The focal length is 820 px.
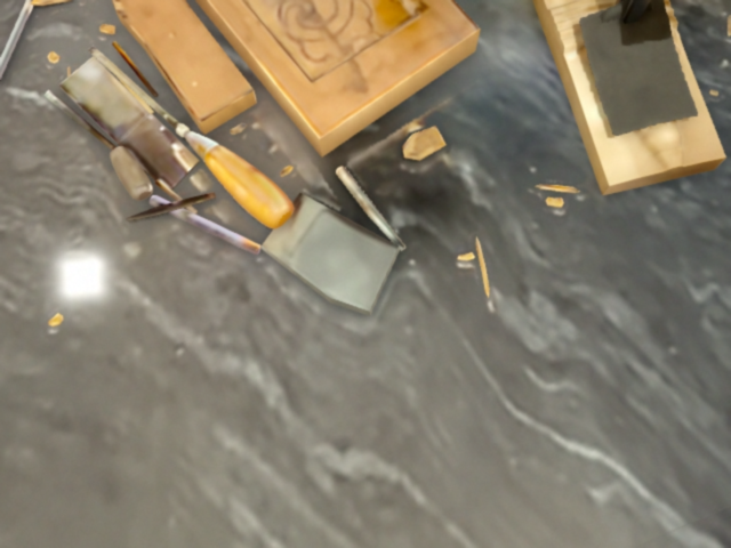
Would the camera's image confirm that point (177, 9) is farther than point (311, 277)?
Yes

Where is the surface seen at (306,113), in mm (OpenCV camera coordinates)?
(-48, -132, 676)

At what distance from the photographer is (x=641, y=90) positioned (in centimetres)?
67.4

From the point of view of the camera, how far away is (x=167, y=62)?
70.5 cm

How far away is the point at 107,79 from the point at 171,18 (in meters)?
0.077

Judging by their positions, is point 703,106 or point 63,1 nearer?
point 703,106

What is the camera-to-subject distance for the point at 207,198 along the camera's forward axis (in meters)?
0.684

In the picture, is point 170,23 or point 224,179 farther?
point 170,23

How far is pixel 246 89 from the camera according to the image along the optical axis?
0.698 m

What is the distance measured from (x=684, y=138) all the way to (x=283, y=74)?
1.106 ft

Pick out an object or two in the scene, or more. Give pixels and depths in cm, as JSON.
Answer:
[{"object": "chisel", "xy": [266, 211], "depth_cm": 65.6}, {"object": "wooden block", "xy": [208, 79], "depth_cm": 70.1}, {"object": "grey whetstone", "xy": [343, 257], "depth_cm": 66.2}, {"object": "small gouge", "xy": [125, 164], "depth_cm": 67.7}]

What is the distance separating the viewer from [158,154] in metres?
0.699

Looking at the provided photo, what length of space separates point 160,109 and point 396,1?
0.224 m

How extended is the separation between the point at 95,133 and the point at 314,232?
20.9cm

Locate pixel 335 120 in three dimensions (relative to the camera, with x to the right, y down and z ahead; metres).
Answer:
(-0.025, -0.126, 0.674)

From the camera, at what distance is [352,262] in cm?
66.0

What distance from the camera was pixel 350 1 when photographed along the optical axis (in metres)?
0.709

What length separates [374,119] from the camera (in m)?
0.708
